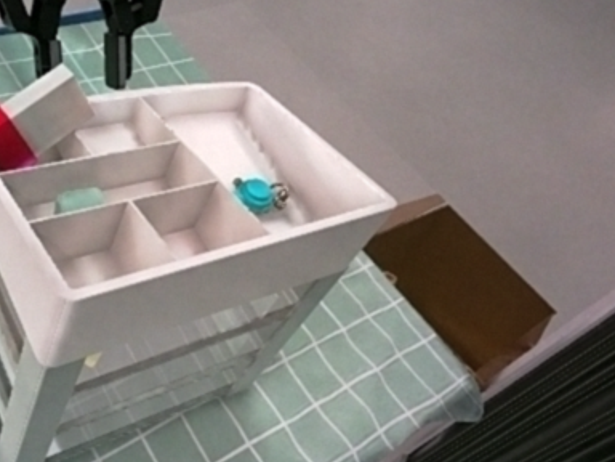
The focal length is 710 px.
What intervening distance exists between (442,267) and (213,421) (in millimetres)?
979

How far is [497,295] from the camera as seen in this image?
55.95 inches

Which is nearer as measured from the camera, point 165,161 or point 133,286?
point 133,286

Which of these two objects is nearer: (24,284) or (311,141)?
(24,284)

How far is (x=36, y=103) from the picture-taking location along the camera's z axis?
366 mm

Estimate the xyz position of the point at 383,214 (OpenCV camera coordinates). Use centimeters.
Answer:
(4.1, -1.0, 42.2)

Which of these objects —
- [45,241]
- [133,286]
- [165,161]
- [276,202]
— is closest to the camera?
[133,286]

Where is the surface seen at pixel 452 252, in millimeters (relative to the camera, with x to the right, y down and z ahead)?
(271, 41, 1453)

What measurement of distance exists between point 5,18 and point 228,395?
33.5 cm

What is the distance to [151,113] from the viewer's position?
438 mm

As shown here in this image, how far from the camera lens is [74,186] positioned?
39.4cm

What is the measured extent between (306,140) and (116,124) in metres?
0.13

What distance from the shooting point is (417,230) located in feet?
4.68

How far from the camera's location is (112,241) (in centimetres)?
38.6

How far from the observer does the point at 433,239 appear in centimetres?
147.2

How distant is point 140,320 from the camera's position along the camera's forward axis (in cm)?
35.2

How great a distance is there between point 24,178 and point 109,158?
5.1 centimetres
